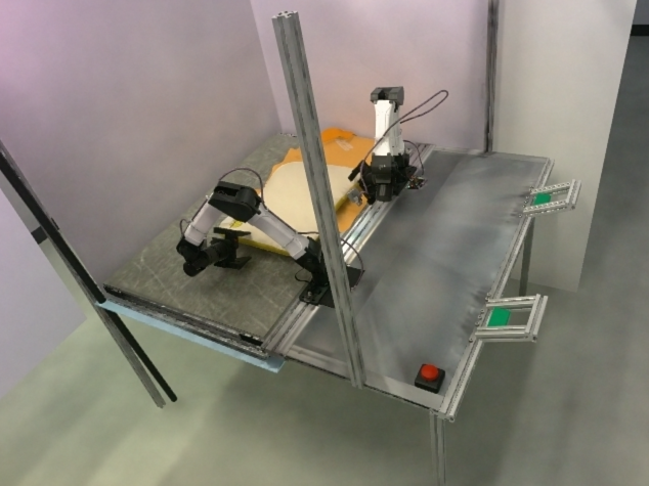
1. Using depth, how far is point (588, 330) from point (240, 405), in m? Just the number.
1.56
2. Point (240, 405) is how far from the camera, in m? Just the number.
2.24
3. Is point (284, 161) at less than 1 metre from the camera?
Nope.
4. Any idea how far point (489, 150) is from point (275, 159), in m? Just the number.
0.93
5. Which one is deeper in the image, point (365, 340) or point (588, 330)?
point (588, 330)
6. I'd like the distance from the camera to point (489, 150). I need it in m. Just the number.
2.06
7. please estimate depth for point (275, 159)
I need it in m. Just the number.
2.33
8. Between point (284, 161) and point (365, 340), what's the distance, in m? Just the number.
1.09
